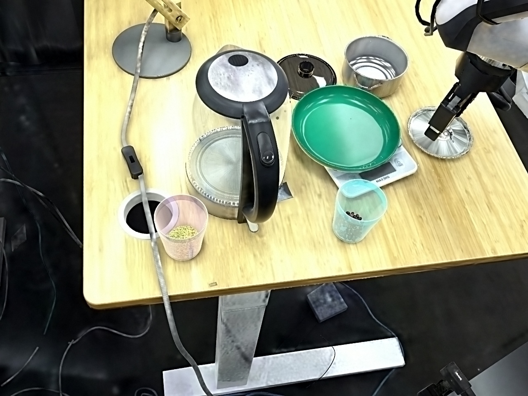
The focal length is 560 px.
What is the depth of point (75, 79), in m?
2.074
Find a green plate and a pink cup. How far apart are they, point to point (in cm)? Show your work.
Green plate: at (328, 134), depth ≈ 95.2 cm
Pink cup: at (170, 209), depth ≈ 81.1 cm
Gap across the image ≈ 27.6 cm
Depth gap = 95.2 - 81.1 = 14.1 cm
Distance = √(gap across the image² + depth gap²) = √(27.6² + 14.1²) = 31.0 cm
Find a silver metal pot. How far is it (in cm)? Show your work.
Pixel: (375, 74)
Opposite edges: (344, 52), (403, 75)
Size in the image = √((403 - 344)² + (75 - 52)²) = 63 px
Physical size ≈ 12.1 cm
Distance = focal length × physical size / size in the image = 560 × 12.1 / 63 = 107.6 cm
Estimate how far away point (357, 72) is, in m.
1.000
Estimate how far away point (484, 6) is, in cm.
56.9
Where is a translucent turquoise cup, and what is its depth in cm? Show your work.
Pixel: (359, 190)
Opposite edges: (334, 232), (376, 185)
Size in the image = √((376 - 334)² + (232 - 185)²) = 63 px
Physical size ≈ 9.9 cm
Distance = focal length × physical size / size in the image = 560 × 9.9 / 63 = 88.0 cm
